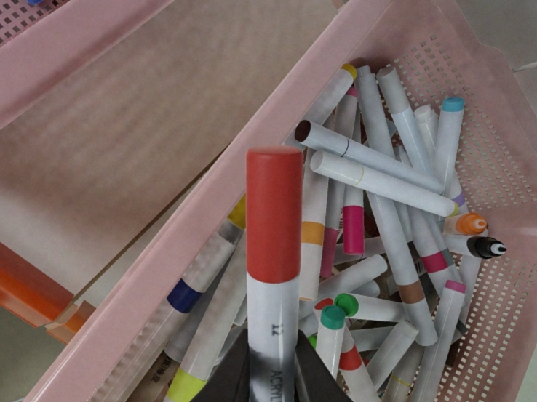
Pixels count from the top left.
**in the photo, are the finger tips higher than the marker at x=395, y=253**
No.

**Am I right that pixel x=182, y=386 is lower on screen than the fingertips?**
Yes.

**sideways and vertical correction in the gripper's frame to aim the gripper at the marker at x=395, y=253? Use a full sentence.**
To center the marker at x=395, y=253 on the tool axis, the gripper moves 0.08 m to the right and 0.03 m down.

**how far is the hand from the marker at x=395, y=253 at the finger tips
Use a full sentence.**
The separation between the fingertips and the marker at x=395, y=253 measures 0.14 m.

